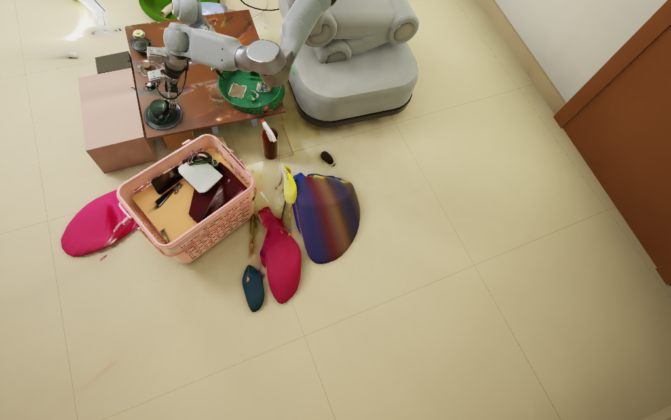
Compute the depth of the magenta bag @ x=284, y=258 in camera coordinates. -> Roughly 5.2 feet.
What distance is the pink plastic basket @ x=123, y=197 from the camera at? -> The depth is 4.7 feet.
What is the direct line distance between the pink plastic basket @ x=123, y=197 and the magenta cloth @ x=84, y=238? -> I'd say 0.9 feet.
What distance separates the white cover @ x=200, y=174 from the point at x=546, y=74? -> It comes to 6.3 feet.
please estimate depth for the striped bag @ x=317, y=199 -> I'd estimate 5.3 feet.
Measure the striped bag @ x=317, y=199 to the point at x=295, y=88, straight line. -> 1.9 feet
